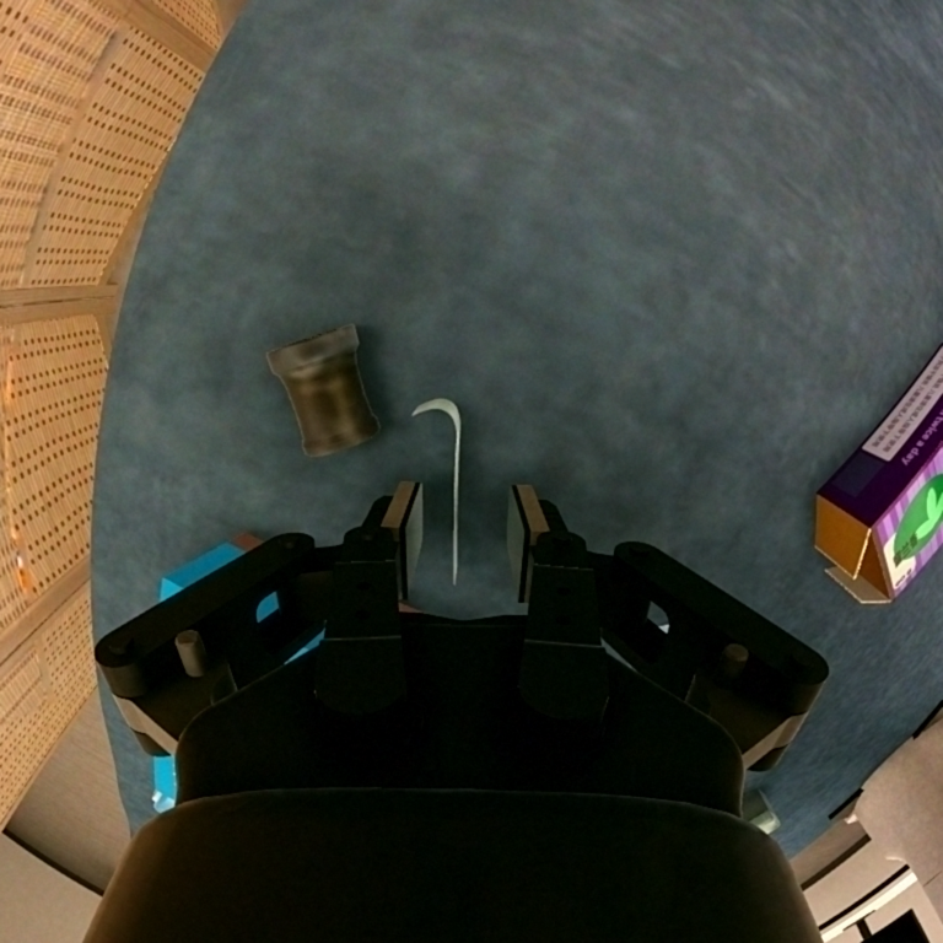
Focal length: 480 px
what in-plane offset gets the end effector aligned with the off-white strip near column 446, row 405 in the wrist cam view
Answer:
Left by 0.2 inches, up by 1.4 inches.
How far is the point at column 872, row 475 beyond where the jaws currently end, along the gripper axis?
Answer:
0.2 inches.
Would moving the gripper 1 inch in its pointing direction leave it still before the off-white strip near column 446, row 405? (yes/no)
Answer:
No.
What vertical offset, in the gripper frame, lies between the point at column 872, row 475 and the gripper's approach axis?
Answer:
Up by 0.5 inches.
Measure the sideways offset of the point at column 872, row 475 from the jaws.
Answer:
Right by 6.8 inches.
